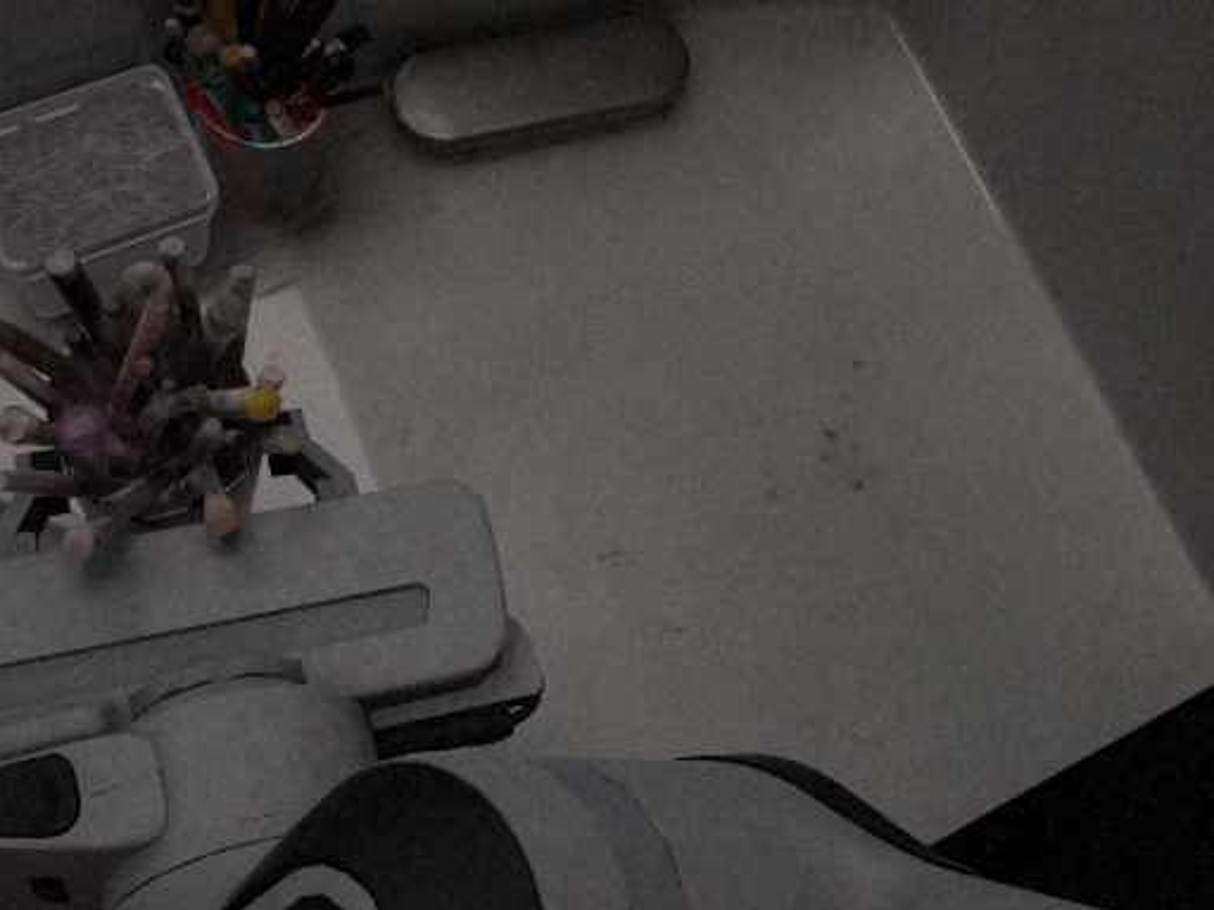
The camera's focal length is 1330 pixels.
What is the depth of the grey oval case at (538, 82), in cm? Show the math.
Real span ≈ 17.5 cm
Edges: (389, 112), (688, 52)
Span in pixels = √((688 − 389)² + (112 − 52)²) = 305 px
Distance = focal length × real span ÷ span in pixels = 1330 × 17.5 ÷ 305 = 76.3 cm
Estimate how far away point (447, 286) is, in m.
0.72
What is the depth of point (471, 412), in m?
0.71
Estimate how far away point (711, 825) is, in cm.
31.7
